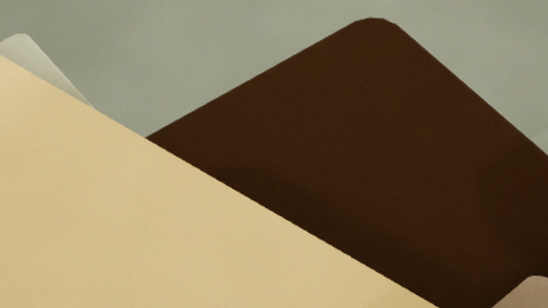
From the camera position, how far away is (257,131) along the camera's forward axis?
0.521 meters

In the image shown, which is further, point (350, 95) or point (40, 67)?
point (350, 95)

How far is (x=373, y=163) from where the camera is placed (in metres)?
0.509

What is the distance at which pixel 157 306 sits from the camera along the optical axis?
0.343 metres

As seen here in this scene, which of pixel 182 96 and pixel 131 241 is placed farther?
pixel 182 96

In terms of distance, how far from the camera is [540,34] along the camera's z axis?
165.5 cm

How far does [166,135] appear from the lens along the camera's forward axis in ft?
1.711

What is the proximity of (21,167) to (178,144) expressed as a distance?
0.150 m

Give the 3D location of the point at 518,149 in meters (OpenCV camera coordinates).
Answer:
(0.083, -0.002, 0.511)

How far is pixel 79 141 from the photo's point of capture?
1.233ft

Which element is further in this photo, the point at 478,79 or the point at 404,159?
the point at 478,79

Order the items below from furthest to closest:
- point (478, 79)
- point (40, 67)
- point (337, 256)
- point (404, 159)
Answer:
point (478, 79)
point (404, 159)
point (40, 67)
point (337, 256)

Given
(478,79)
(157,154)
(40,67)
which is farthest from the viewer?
(478,79)

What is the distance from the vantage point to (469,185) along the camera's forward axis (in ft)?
1.645

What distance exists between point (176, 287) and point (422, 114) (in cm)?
19.7

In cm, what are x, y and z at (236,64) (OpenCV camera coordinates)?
(-4.1, -9.7, 164.4)

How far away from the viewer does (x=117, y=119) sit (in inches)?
62.92

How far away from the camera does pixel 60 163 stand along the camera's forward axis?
0.372 meters

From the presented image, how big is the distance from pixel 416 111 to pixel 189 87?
111.1cm

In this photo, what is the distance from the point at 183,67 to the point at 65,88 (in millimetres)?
1253

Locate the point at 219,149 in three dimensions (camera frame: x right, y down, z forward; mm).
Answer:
(-18, -2, 516)

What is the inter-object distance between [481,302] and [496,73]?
1169mm

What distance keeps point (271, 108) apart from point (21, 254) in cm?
18.7
